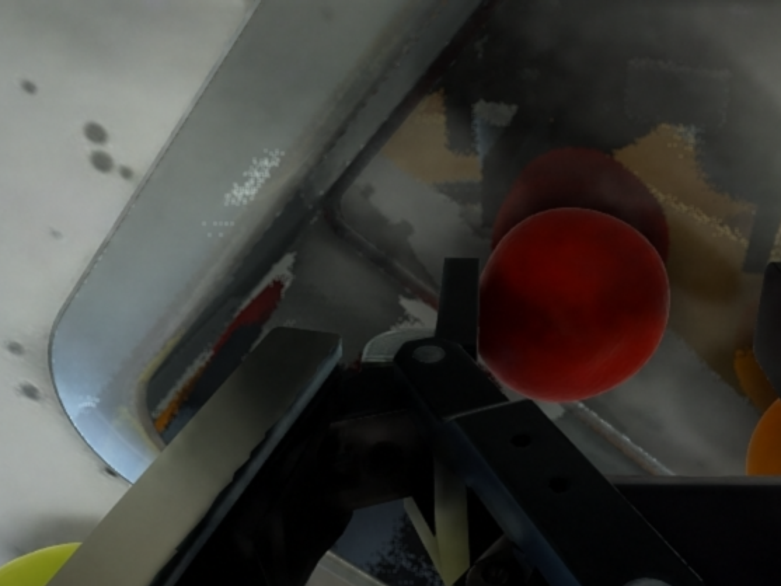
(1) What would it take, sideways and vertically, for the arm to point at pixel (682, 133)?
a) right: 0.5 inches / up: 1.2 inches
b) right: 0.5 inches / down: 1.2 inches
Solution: a
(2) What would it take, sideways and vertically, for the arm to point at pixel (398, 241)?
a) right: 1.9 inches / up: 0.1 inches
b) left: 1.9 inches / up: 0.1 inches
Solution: b
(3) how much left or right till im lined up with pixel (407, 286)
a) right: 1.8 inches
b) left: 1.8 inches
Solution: b
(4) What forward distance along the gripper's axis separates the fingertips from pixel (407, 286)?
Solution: 0.8 inches
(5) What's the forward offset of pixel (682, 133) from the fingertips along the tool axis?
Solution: 0.3 inches
